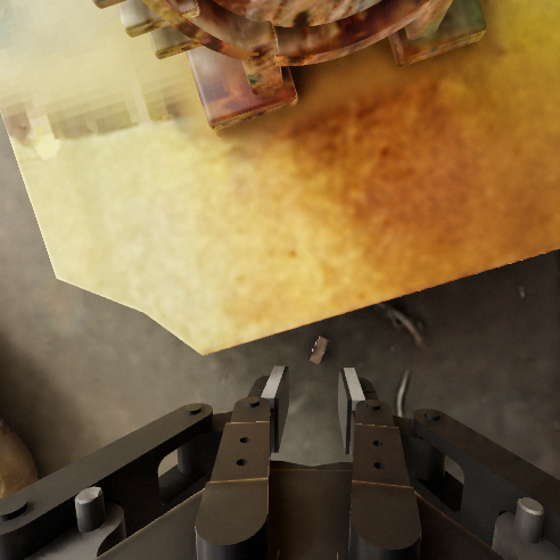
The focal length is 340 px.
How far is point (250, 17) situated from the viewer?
0.349 feet

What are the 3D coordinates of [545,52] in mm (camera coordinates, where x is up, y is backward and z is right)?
(85, -126, 103)

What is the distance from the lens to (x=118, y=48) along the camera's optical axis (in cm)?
14.6

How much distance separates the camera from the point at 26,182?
0.148 meters

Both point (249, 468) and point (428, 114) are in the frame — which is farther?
point (428, 114)

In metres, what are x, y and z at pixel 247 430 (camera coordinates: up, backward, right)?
(-0.041, -0.087, -0.008)

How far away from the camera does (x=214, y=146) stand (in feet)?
0.459

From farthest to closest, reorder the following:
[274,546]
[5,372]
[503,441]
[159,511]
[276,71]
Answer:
[5,372], [503,441], [276,71], [159,511], [274,546]

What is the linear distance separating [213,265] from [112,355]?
0.098 metres

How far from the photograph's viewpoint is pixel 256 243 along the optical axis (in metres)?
0.136

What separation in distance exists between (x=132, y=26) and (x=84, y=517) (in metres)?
0.114

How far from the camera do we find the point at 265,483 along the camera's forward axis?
0.206 feet

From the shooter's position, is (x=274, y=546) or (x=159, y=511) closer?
(x=274, y=546)

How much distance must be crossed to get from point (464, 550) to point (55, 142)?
18.2 centimetres

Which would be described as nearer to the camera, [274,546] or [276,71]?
[274,546]

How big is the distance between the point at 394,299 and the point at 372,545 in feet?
0.463

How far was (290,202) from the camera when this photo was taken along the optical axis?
0.135 meters

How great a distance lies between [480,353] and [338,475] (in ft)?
0.440

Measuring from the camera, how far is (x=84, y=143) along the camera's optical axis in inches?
5.75

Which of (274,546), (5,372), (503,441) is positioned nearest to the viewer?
(274,546)

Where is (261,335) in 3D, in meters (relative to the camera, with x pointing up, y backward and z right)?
(-0.023, -0.133, -0.006)

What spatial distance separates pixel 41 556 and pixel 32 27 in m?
0.176

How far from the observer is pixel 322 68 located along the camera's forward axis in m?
0.136
